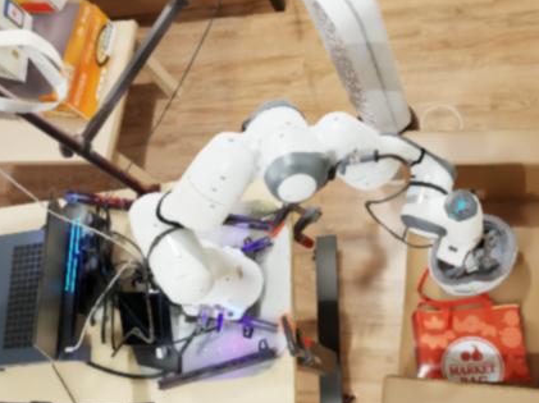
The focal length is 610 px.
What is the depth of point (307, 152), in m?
1.05
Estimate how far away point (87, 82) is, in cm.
218.1
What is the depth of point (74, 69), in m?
2.11
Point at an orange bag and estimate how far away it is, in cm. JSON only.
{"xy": [461, 357], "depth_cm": 164.4}
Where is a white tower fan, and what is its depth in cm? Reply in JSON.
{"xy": [348, 23], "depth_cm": 142.5}
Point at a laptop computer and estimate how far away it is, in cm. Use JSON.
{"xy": [40, 326], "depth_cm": 133.6}
